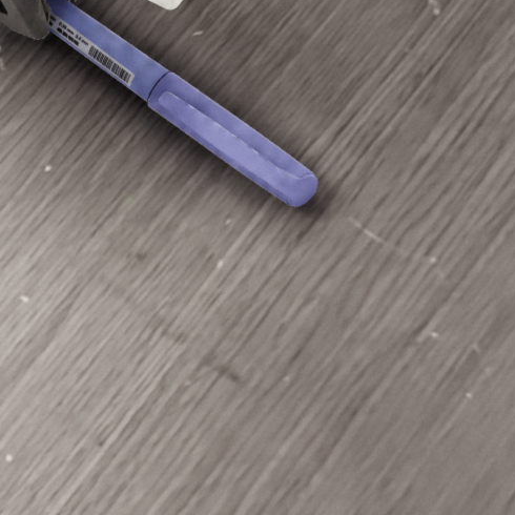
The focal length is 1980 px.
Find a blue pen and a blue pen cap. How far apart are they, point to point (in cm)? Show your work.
Blue pen: at (69, 27), depth ≈ 62.1 cm
Blue pen cap: at (219, 121), depth ≈ 60.6 cm
Offset in the image plane ≈ 5.5 cm
Depth offset = 62.1 - 60.6 = 1.5 cm
Distance = √(offset in the image plane² + depth offset²) = √(5.5² + 1.5²) = 5.7 cm
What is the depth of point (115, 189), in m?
0.615
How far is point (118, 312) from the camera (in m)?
0.598
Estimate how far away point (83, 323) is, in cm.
59.7
